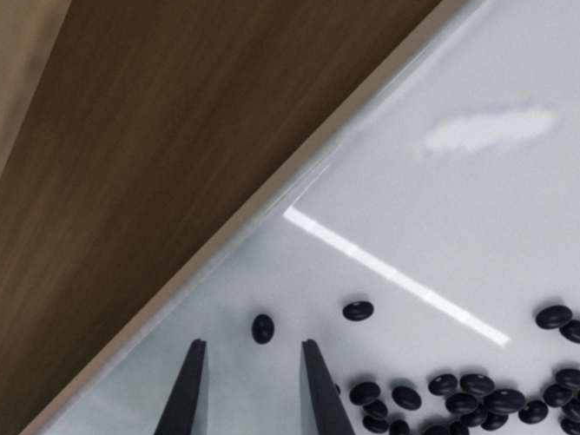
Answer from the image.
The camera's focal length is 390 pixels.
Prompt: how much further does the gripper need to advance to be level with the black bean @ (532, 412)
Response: 13 mm.

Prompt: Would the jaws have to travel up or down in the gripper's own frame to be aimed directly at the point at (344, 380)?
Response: Down.

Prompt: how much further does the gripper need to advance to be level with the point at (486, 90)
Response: 19 mm.

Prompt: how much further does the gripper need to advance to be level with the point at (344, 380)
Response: 18 mm.

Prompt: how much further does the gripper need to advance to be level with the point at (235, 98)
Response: 23 mm.

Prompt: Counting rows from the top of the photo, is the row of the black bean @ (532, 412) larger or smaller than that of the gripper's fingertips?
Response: Larger.

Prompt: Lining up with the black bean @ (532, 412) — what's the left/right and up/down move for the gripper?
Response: Right: 79 mm, down: 35 mm.

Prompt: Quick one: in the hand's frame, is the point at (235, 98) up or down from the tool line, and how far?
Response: Up: 51 mm.

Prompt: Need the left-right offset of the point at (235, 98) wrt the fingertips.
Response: Left: 4 mm.

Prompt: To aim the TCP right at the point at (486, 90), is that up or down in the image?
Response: Up.

